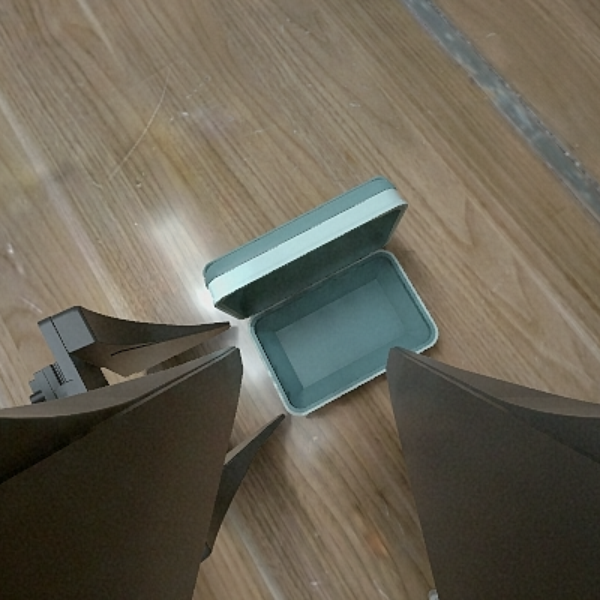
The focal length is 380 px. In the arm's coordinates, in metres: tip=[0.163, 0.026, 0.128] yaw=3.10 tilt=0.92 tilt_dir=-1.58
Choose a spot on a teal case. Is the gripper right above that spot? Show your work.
Teal case: pixel (306, 291)
Where the gripper would land: (322, 363)
Offset right in the image ~ -0.010 m
Offset up in the image ~ 0.051 m
Image right, in the arm's axes = (cos(yaw), sin(yaw)) = (cos(3.10), sin(3.10)) = (-0.999, 0.042)
Image up, in the arm's axes = (-sin(yaw), cos(yaw)) = (-0.042, -0.999)
Move = offset right * image right + offset up * image up = -0.010 * (-0.999, 0.042) + 0.051 * (-0.042, -0.999) = (0.008, -0.051) m
New position = tip + move = (0.163, 0.026) + (0.008, -0.051) = (0.171, -0.025) m
Distance to move = sqrt(0.008**2 + (-0.051)**2) = 0.052 m
Lined up (within 0.02 m)? 0.052 >= 0.02, so no
